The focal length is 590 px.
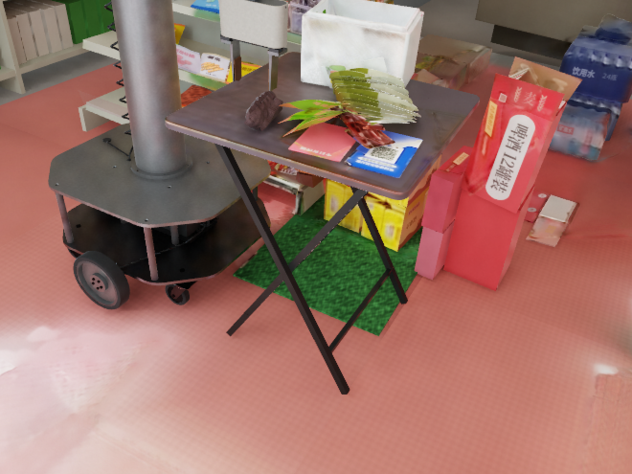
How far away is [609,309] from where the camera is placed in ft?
6.532

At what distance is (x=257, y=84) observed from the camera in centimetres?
154.8

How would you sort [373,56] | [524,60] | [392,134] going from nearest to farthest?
1. [392,134]
2. [373,56]
3. [524,60]

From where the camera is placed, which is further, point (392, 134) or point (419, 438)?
point (419, 438)

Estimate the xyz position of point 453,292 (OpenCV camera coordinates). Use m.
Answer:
(0.480, 0.194, 2.025)

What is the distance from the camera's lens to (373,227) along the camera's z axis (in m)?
1.852

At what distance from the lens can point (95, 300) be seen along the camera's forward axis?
72.98 inches

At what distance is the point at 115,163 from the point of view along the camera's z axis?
1.885 meters

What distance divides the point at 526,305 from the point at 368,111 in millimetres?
1028

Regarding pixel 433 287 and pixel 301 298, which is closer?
pixel 301 298

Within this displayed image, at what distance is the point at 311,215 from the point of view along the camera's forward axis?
2.354m

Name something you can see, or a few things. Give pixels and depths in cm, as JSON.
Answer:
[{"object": "red carton", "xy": [484, 262], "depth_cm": 201.2}, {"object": "red cardboard box", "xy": [501, 169], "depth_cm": 179.8}]

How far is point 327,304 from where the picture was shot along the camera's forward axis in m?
1.930

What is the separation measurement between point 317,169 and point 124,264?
0.871m

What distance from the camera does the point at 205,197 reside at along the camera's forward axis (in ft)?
5.729

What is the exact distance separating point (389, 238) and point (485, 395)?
72.0cm

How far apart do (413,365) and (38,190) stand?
1.674 m

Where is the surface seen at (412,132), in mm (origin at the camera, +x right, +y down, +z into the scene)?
(225, -244, 1364)
